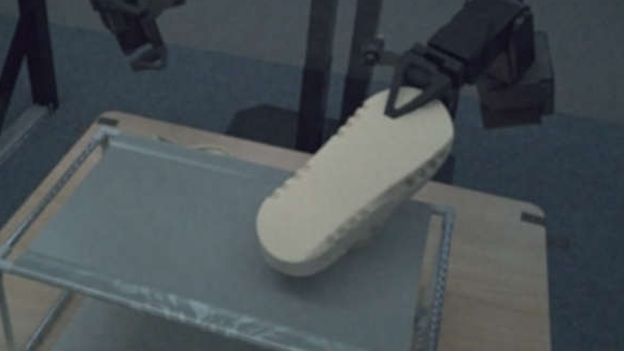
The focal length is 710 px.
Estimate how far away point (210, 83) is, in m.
2.61
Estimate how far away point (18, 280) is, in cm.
101.6
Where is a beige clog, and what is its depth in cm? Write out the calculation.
Position in the image: (330, 204)
Edge pixels: (321, 148), (387, 216)
Apparent span = √((387 - 321)² + (216 - 148)²) = 95 px
Real span ≈ 10.0 cm
Distance from the camera = focal length · real span / apparent span = 710 · 10.0 / 95 = 74.7 cm
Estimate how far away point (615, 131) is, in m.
2.44
